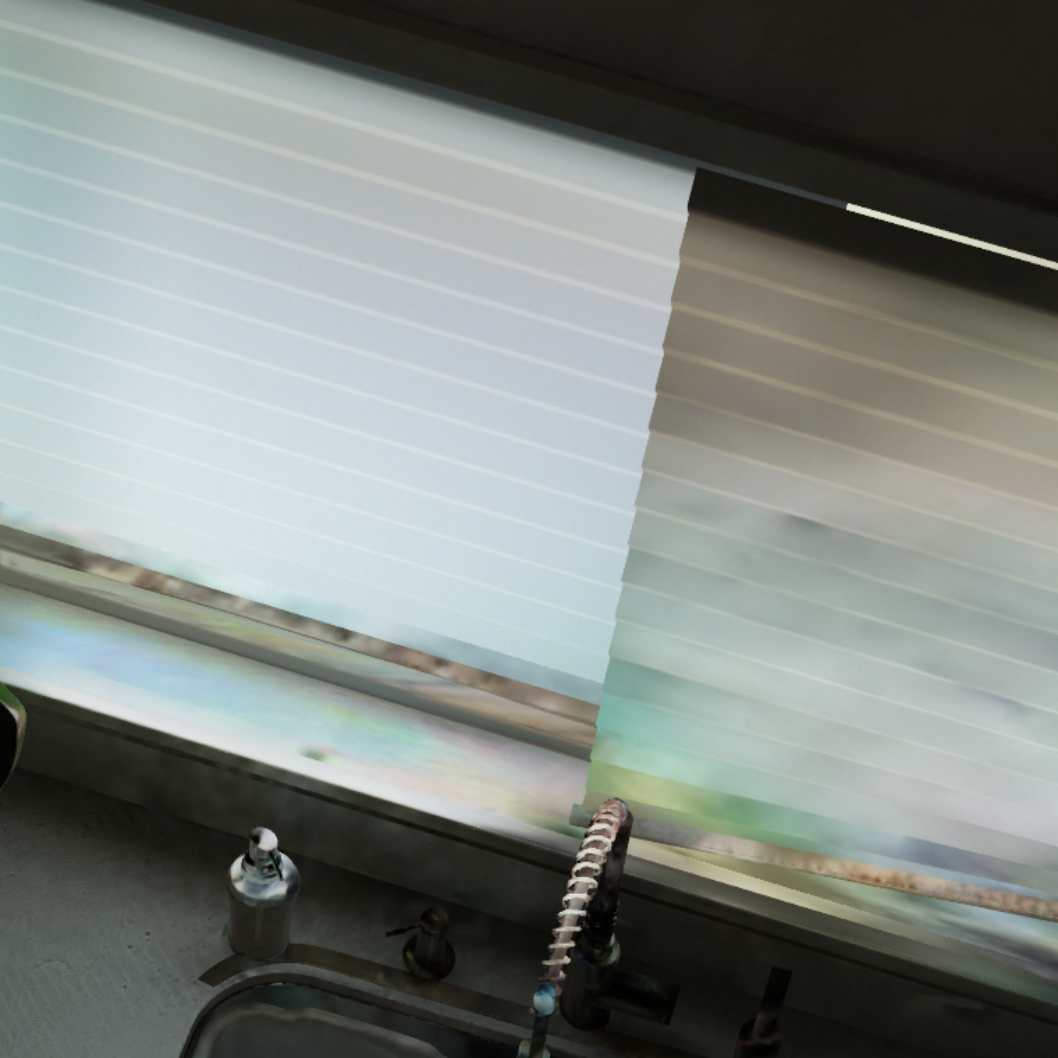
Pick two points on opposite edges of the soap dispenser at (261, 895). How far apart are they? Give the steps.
Real size ≈ 6.6 cm
Edges: (227, 895), (297, 895)
Size in pixels = 297 − 227 = 70 px
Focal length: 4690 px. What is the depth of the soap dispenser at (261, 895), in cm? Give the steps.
Depth = focal length × real size ÷ size in pixels = 4690 × 6.6 ÷ 70 = 442.2 cm
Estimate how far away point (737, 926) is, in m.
4.420
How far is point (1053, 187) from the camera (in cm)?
352.5
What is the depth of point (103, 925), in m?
4.505
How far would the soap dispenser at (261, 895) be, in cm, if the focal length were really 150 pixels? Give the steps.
Depth = focal length × real size ÷ size in pixels = 150 × 6.6 ÷ 70 = 14.1 cm
